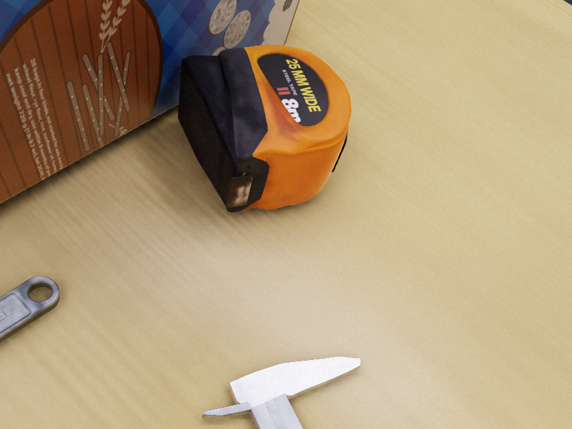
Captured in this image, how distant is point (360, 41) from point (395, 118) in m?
0.084

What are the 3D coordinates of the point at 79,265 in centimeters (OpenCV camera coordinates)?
(-9.2, 2.2, 23.3)

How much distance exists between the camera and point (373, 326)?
9.99 inches

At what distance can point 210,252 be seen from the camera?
25.5 centimetres

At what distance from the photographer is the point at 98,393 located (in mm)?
203

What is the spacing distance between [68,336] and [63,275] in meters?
0.029

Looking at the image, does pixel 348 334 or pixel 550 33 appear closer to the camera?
pixel 348 334

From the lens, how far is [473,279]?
0.288m

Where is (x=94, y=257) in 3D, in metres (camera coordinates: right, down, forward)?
(-0.086, 0.019, 0.237)

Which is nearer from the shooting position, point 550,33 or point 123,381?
point 123,381

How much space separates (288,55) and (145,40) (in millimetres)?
77

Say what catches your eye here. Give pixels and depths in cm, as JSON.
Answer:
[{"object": "silver caliper", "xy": [256, 396], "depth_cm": 21.4}, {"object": "orange tape measure", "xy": [270, 144], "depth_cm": 24.2}, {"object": "silver wrench", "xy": [8, 310], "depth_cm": 20.7}]

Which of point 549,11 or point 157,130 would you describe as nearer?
point 157,130

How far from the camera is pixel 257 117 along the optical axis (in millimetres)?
248

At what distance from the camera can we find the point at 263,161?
244mm

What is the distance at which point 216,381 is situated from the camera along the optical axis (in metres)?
0.218

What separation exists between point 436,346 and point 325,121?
0.121m

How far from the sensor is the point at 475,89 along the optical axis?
0.405 m
